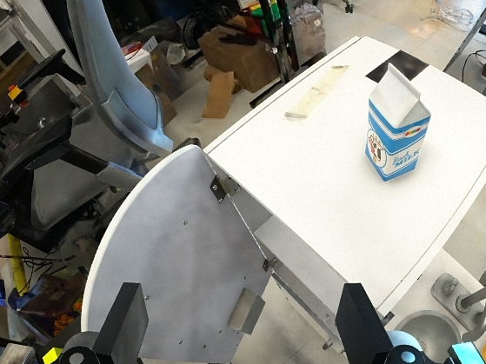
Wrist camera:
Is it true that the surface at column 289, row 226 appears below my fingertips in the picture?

No.

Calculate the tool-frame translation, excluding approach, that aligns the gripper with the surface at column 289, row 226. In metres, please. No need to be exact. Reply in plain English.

Aligning the claw with the surface at column 289, row 226 in the tool frame takes 0.05 metres to the right and 0.04 metres down.

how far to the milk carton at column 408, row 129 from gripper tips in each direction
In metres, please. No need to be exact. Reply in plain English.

Shift 0.13 metres to the right, 0.06 metres up and 0.11 metres forward.

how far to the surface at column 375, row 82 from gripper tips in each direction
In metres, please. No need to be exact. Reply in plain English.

Shift 0.17 metres to the right, 0.09 metres up and 0.26 metres forward.

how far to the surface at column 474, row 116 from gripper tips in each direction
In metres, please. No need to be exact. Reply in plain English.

Shift 0.27 metres to the right, 0.08 metres up and 0.19 metres forward.

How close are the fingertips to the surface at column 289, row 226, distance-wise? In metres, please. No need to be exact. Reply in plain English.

The surface at column 289, row 226 is 0.16 metres away.

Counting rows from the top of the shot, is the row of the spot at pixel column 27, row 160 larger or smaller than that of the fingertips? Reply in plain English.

The row number is smaller for the spot at pixel column 27, row 160.

